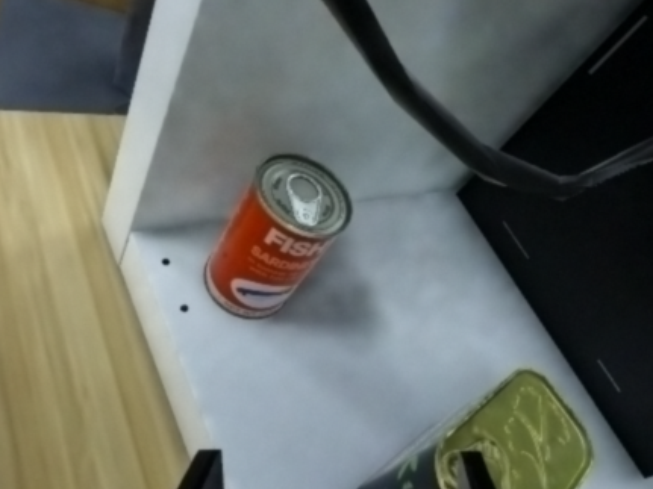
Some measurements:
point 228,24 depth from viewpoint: 20.8 cm
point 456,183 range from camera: 47.8 cm
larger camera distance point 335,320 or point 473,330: point 473,330
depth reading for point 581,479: 23.4 cm
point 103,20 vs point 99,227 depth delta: 31.0 cm
